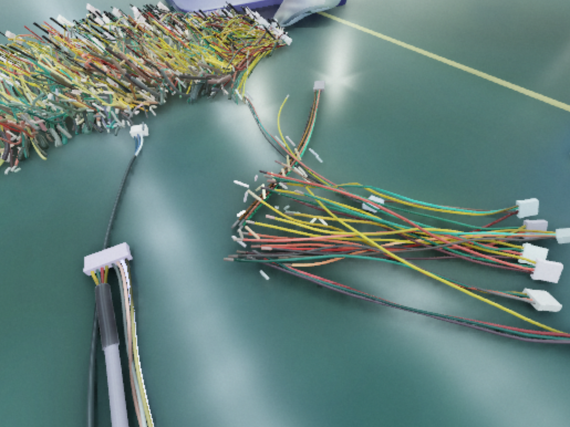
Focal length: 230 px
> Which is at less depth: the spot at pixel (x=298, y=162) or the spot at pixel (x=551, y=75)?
the spot at pixel (x=298, y=162)
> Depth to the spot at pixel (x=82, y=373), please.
4.2 inches
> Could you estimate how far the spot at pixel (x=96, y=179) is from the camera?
7.1 inches
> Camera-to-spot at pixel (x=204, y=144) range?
8.0 inches
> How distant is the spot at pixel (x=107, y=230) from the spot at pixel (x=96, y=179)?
2.2 inches
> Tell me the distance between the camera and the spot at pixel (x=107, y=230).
5.9 inches
